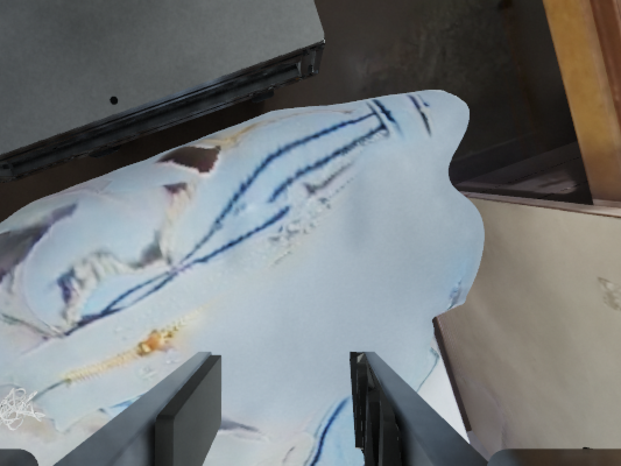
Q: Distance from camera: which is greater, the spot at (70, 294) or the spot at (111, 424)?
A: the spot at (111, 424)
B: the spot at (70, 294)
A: B
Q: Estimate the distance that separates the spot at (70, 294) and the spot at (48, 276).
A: 0.010 m
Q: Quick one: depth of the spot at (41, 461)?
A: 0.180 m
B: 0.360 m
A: A
